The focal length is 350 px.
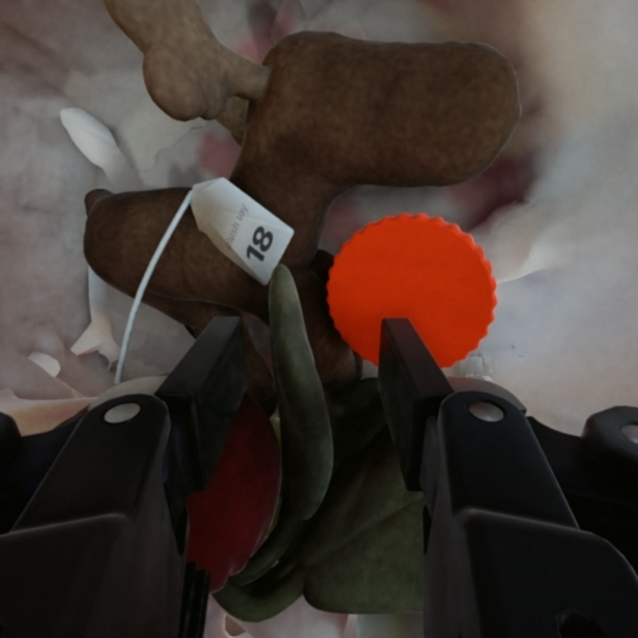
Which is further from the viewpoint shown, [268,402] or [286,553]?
[268,402]

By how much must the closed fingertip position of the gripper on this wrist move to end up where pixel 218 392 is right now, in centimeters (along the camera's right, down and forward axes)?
(-1.8, 0.6, -2.6)

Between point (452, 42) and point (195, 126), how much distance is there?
12.4 centimetres

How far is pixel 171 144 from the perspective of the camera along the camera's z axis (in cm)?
18.2

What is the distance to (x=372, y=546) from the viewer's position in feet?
0.328

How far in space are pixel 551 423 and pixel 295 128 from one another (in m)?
0.126

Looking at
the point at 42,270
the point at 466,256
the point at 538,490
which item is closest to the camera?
the point at 538,490

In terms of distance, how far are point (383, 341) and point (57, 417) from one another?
0.439 ft

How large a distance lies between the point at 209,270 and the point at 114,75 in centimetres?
11.9

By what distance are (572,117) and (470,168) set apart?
2.7cm

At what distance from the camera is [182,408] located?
0.194 ft

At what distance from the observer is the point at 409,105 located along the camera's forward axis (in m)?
0.096

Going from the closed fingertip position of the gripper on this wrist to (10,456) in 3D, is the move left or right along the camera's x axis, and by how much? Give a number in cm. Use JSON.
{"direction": "left", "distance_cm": 3.9}

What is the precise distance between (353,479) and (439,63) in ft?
0.413

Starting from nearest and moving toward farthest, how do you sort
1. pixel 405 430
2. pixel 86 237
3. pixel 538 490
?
pixel 538 490 → pixel 405 430 → pixel 86 237

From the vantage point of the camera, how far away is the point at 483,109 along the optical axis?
93 mm

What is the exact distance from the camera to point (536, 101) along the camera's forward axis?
0.106m

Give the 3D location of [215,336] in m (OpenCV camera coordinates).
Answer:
(-0.024, 0.004, 0.079)

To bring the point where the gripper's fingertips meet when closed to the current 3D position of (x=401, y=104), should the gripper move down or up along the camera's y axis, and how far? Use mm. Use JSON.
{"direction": "up", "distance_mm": 69}

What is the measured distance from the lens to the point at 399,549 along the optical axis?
96 millimetres

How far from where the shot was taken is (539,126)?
107mm

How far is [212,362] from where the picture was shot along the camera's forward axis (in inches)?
2.70

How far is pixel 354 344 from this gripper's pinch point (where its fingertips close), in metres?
0.026

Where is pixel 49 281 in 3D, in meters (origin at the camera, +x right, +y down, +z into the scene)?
(-0.166, -0.023, 0.214)

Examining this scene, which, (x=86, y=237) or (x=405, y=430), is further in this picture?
(x=86, y=237)

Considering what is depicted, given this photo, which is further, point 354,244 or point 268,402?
point 268,402

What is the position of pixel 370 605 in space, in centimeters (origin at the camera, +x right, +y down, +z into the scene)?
(1.4, 7.9, 9.5)
